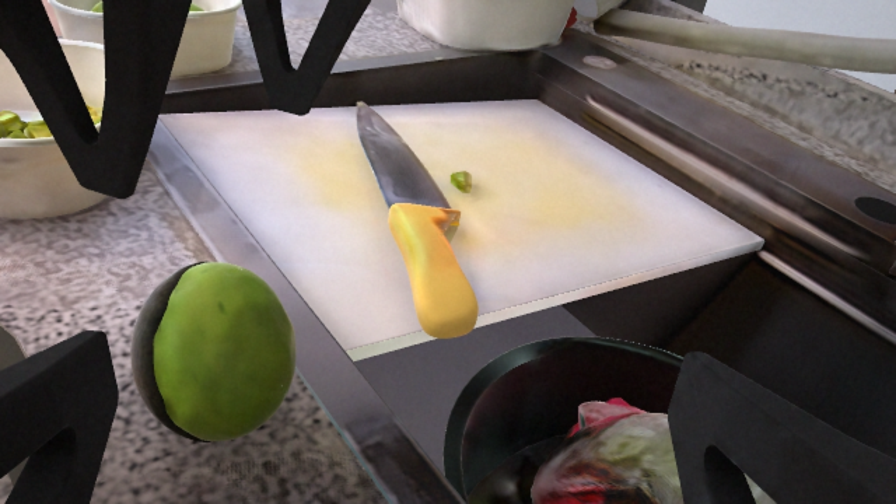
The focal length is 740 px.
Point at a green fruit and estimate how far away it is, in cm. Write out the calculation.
Location: (200, 357)
Edges: (225, 263), (225, 441)
Apparent span = 441 - 263 = 178 px
True span: about 6.6 cm
Distance from the camera = focal length * true span / apparent span = 740 * 6.6 / 178 = 27.4 cm
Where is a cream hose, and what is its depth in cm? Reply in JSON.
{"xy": [878, 55], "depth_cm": 52.8}
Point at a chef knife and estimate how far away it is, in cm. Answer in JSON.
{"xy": [405, 185], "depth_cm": 48.4}
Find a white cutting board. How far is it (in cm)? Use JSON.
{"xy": [535, 172], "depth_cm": 56.5}
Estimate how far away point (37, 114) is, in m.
0.459
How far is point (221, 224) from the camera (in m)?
0.396
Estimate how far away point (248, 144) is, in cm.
49.8
